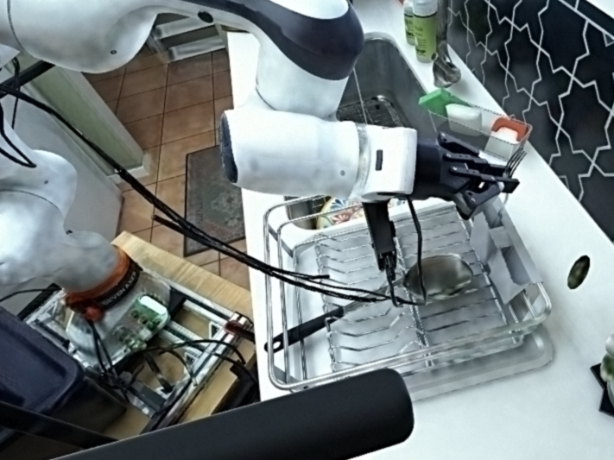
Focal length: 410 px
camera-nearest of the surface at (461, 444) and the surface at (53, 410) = The surface at (461, 444)
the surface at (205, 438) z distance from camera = 19.7 cm
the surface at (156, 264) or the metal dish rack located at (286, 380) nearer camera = The metal dish rack located at (286, 380)
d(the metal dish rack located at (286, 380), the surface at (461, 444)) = 25.4 cm
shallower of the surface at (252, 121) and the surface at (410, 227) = The surface at (252, 121)
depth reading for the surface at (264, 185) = 41.7 cm
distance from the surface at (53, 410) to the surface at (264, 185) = 61.0 cm
